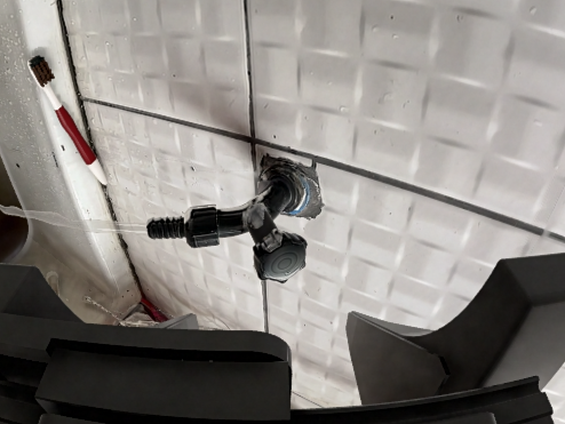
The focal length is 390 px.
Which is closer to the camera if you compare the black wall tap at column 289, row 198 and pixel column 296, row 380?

The black wall tap at column 289, row 198.

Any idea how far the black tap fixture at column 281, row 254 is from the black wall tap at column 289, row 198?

67 mm.

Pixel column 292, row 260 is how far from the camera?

210 mm.

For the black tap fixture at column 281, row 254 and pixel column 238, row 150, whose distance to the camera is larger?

Pixel column 238, row 150.

